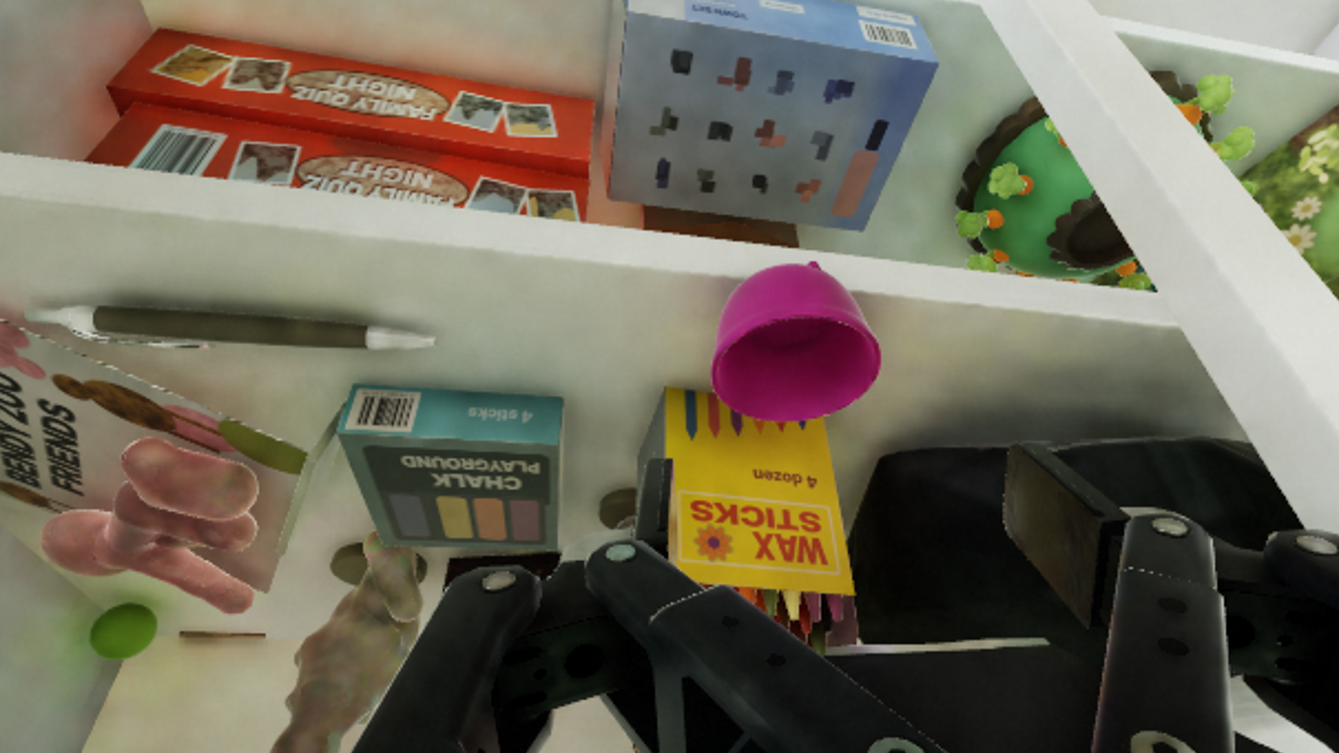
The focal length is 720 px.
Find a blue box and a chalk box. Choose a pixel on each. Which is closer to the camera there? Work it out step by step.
Blue box: at (795, 78), depth ≈ 44.0 cm
Chalk box: at (474, 472), depth ≈ 30.7 cm
Depths: 30.7 < 44.0
Closer: chalk box
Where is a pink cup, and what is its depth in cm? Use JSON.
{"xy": [806, 368], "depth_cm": 27.7}
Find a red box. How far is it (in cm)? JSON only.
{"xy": [229, 83], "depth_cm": 44.0}
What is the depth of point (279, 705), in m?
0.496
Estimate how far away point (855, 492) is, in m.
0.384
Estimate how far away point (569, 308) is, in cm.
26.9
